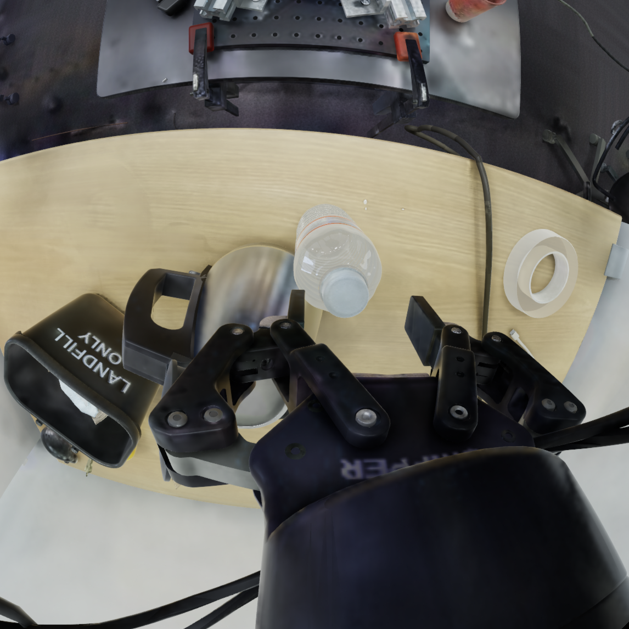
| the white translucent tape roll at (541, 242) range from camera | 33.0 centimetres |
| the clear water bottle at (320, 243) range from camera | 19.9 centimetres |
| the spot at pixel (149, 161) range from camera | 30.1 centimetres |
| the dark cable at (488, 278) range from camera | 35.9 centimetres |
